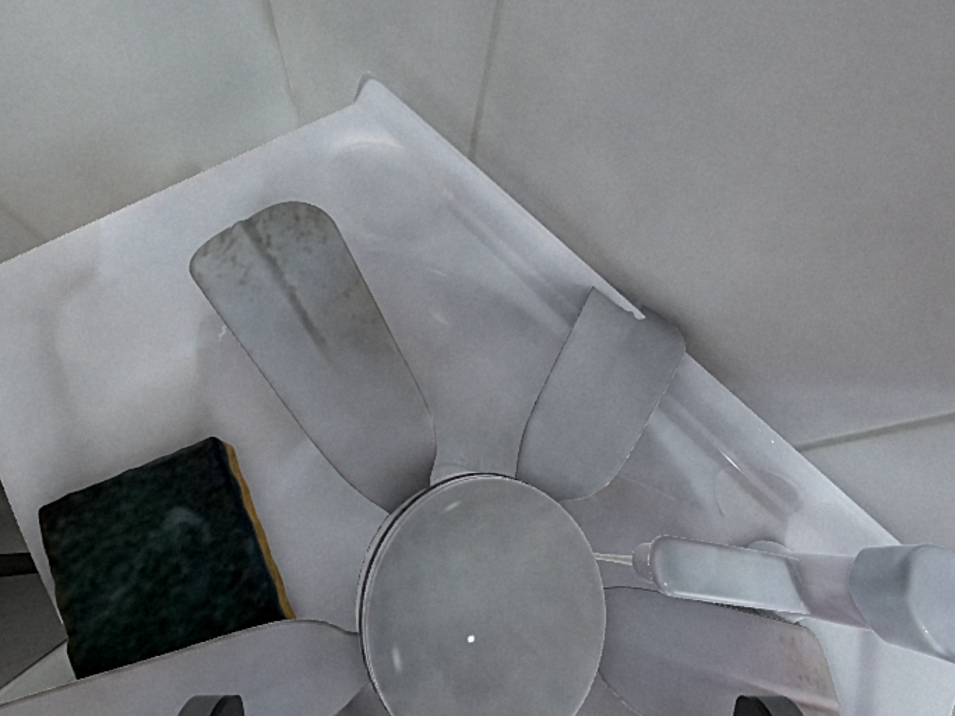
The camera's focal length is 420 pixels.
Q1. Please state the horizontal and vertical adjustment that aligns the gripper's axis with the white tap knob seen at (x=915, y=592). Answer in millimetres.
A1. Right by 160 millimetres / down by 42 millimetres.

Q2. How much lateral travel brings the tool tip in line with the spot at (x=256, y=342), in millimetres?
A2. Left by 95 millimetres.

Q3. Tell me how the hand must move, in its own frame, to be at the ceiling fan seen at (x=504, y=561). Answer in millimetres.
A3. Right by 9 millimetres / down by 23 millimetres / forward by 61 millimetres.

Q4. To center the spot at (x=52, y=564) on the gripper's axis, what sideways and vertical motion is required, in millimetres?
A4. Left by 165 millimetres / down by 38 millimetres.

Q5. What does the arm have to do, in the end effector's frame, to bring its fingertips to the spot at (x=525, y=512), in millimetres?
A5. Right by 17 millimetres / down by 14 millimetres / forward by 75 millimetres.

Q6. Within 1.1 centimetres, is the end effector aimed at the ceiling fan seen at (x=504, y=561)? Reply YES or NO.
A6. NO.

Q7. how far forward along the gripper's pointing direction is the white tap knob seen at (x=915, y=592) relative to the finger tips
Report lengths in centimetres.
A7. Approx. 6.7 centimetres.

